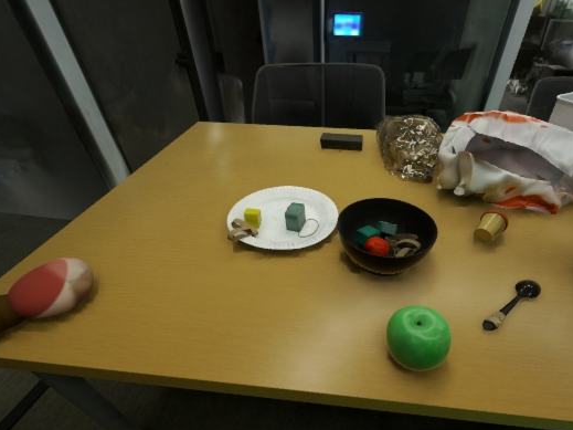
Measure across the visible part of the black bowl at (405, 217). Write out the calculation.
Actual span ≈ 16.6 cm
Opposite edges: (338, 237), (437, 237)
Span in the image = 437 − 338 = 99 px
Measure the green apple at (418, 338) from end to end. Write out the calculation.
Actual span ≈ 8.0 cm
Opposite edges: (418, 305), (418, 371)
Span in the image = 371 − 305 = 66 px
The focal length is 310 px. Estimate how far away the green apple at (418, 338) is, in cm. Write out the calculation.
Distance from the camera = focal length × actual span ÷ span in the image = 310 × 8.0 ÷ 66 = 37.6 cm
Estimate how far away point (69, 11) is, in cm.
117.6
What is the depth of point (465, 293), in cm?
50.0
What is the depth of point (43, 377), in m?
0.574
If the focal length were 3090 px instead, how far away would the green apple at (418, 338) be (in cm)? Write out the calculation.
Distance from the camera = focal length × actual span ÷ span in the image = 3090 × 8.0 ÷ 66 = 374.5 cm
